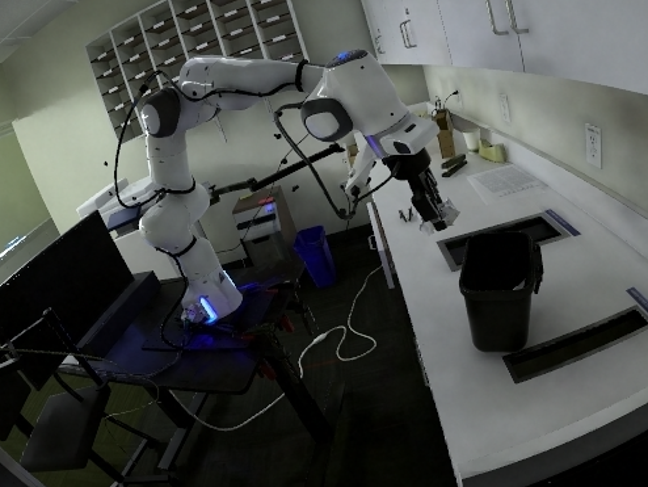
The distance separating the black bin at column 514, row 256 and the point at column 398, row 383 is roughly 119 centimeters.
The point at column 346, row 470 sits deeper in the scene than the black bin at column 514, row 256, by 67 centimeters.
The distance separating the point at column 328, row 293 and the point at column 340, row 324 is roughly 37 centimeters.
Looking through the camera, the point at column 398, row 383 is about 168 centimeters away.
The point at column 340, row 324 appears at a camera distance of 222 centimeters.
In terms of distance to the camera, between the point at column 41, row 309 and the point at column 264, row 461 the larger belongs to the point at column 264, row 461.
